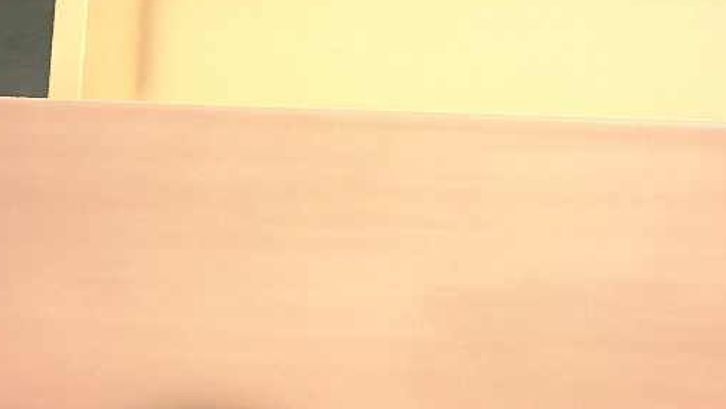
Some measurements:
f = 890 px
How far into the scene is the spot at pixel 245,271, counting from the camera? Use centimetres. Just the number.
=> 20.5
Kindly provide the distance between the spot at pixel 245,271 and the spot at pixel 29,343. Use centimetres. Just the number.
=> 5.2
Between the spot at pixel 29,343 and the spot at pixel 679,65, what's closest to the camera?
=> spot at pixel 29,343
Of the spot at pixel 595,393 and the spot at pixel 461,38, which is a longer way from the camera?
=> spot at pixel 461,38
